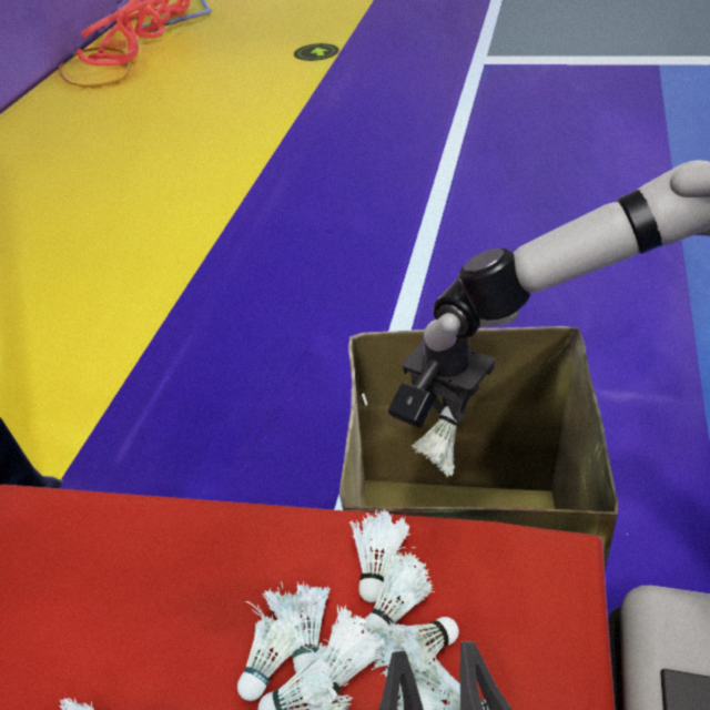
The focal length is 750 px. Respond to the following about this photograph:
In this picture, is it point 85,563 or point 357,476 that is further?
point 357,476

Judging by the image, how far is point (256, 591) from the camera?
800mm

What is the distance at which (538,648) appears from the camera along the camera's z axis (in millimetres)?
728

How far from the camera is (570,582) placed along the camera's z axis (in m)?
0.78

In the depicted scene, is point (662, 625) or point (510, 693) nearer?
point (510, 693)

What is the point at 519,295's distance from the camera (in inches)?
31.41

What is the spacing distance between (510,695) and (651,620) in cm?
38.7

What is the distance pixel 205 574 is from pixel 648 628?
0.59m

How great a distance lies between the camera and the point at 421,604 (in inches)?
30.45

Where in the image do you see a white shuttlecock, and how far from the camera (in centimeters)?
[430,445], 97.1 centimeters

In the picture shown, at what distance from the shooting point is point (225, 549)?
84.3 cm

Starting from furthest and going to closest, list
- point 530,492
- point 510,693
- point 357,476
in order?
point 530,492, point 357,476, point 510,693

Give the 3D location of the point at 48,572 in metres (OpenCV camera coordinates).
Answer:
(-0.345, 0.245, 0.839)

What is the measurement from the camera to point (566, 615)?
0.75 meters

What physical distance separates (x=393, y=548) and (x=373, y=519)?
37 millimetres

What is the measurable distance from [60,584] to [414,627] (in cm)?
40.0

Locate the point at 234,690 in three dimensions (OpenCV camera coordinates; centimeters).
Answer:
(-11.6, 32.5, 72.1)

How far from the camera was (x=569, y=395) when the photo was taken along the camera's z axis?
3.952 ft
